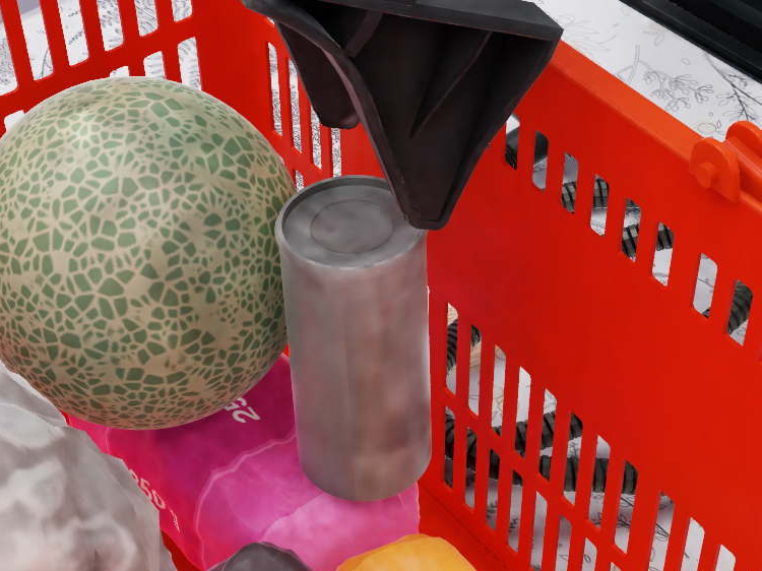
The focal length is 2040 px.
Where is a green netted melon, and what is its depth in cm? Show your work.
Pixel: (182, 312)
Endpoints: (115, 427), (138, 76)
Span in pixels = sqrt((138 - 115)**2 + (427 - 76)**2) = 352 px
Real span ~ 12.6 cm
Distance = focal length * real span / span in pixels = 2040 * 12.6 / 352 = 73.0 cm
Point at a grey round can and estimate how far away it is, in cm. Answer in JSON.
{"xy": [357, 234], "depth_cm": 68.7}
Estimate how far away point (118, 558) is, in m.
0.627
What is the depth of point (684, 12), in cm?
109.2
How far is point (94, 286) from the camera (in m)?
0.699
